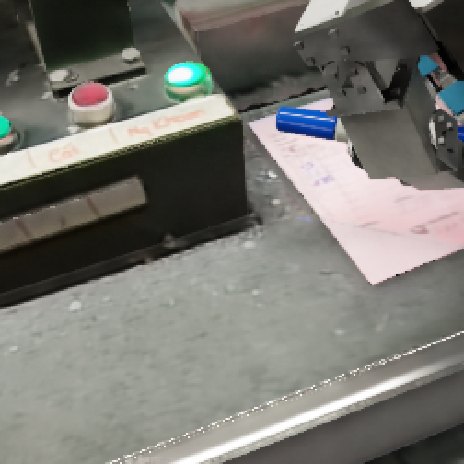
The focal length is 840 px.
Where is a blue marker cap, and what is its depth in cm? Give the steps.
Position in the image: (315, 126)
Endpoints: (276, 119), (335, 126)
Size in pixels = √((335 − 276)² + (126 − 119)²) = 59 px
Actual size ≈ 3.3 cm
Depth = focal length × actual size ÷ size in pixels = 840 × 3.3 ÷ 59 = 47.0 cm
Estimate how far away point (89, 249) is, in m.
0.508
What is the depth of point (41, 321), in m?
0.488
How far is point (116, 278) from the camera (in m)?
0.507
